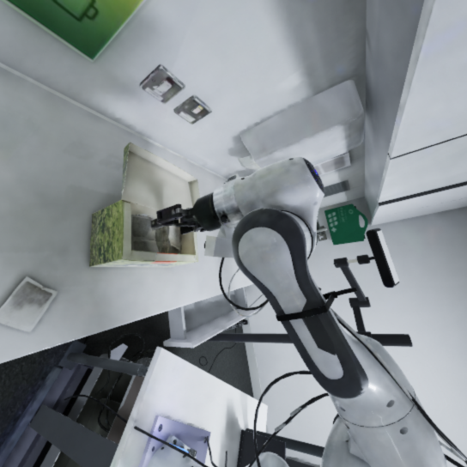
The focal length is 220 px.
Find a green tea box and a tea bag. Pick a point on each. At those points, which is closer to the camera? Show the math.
Green tea box: at (149, 171), depth ≈ 56.8 cm
Tea bag: at (33, 299), depth ≈ 40.4 cm
Comparison: 40.4 < 56.8
Answer: tea bag
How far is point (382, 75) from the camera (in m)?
0.484
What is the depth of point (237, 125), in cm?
77.3
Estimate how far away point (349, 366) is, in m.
0.257
